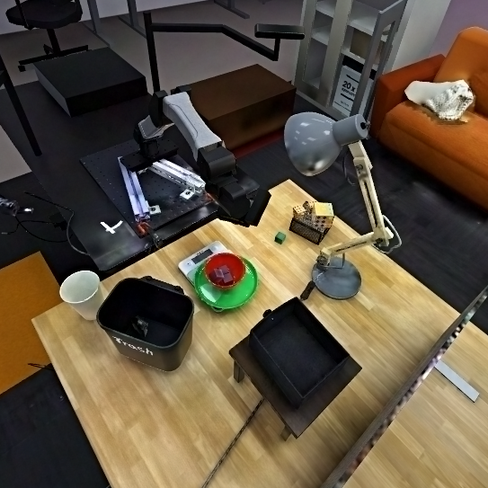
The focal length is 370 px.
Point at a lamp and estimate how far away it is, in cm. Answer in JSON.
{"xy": [319, 148], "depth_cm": 81.8}
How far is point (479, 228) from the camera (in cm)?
233.1
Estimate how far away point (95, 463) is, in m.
1.314
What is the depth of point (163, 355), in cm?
78.1
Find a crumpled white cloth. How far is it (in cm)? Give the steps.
Location: (439, 100)
Endpoints: (412, 101), (473, 101)
Size in the image = 473 − 412 = 61 px
True size ≈ 40.9 cm
Distance from the camera = focal length × true size / size in the image = 370 × 40.9 / 61 = 248.1 cm
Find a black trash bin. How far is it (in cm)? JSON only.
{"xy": [159, 341], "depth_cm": 91.2}
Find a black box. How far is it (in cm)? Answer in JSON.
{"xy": [298, 334], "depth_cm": 79.9}
